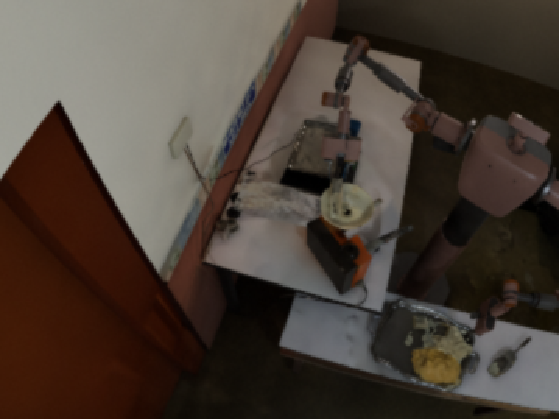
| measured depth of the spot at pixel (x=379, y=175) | 2.02 m |
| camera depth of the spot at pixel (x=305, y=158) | 1.93 m |
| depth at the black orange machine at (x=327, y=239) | 1.59 m |
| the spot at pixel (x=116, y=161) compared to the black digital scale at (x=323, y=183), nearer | the spot at pixel (x=116, y=161) |
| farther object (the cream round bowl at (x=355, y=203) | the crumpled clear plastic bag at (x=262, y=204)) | the crumpled clear plastic bag |
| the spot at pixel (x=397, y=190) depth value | 1.97 m |
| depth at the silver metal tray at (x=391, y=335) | 1.80 m |
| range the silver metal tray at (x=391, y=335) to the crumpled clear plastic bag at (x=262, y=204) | 0.84 m |
